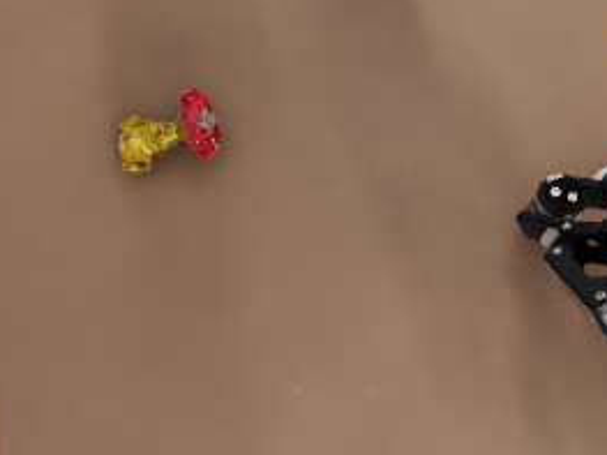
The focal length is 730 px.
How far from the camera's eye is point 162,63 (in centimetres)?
59.1

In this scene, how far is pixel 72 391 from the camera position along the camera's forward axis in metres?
0.508

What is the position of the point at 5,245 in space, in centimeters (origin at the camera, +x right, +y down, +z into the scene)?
(-23.4, 1.4, 54.7)

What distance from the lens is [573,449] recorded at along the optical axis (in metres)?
0.488

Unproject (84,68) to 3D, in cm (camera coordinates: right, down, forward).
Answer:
(-18.3, -13.2, 59.4)

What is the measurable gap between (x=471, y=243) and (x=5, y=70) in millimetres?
402

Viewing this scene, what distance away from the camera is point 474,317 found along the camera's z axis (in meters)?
0.517

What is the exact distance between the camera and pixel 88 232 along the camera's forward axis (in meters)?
0.548

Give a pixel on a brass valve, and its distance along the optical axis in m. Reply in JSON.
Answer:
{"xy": [201, 128], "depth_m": 0.530}

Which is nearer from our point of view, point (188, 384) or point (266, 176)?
point (188, 384)

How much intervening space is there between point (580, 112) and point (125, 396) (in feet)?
1.264

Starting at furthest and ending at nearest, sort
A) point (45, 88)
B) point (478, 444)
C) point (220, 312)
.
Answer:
point (45, 88) > point (220, 312) > point (478, 444)

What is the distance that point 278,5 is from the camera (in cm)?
60.2

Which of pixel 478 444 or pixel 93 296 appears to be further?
pixel 93 296

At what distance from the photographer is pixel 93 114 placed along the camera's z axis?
58.0 centimetres

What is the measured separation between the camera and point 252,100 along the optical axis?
1.893ft

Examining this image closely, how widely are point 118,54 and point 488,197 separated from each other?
1.021 feet

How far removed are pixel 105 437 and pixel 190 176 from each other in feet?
0.673
